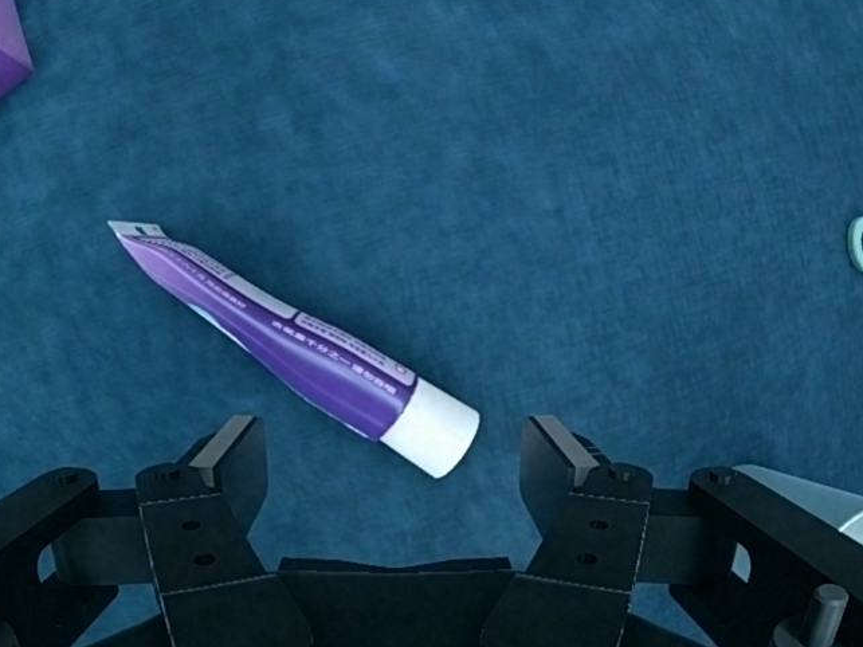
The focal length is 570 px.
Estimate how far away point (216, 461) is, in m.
0.10
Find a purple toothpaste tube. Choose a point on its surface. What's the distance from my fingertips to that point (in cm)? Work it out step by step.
Where the fingertips would meet: pixel (393, 456), depth ≈ 13.8 cm
Purple toothpaste tube: pixel (290, 340), depth ≈ 21.7 cm
Forward = object depth - fingertip depth = 21.7 - 13.8 = 7.9 cm
Right of the fingertips ≈ -3.9 cm
Down from the fingertips ≈ -2.4 cm
Total distance = sqrt(forward^2 + right^2 + down^2) = sqrt(7.9^2 + (-3.9)^2 + (-2.4)^2) = 9.1 cm
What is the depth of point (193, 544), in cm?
6.2
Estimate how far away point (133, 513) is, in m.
0.09
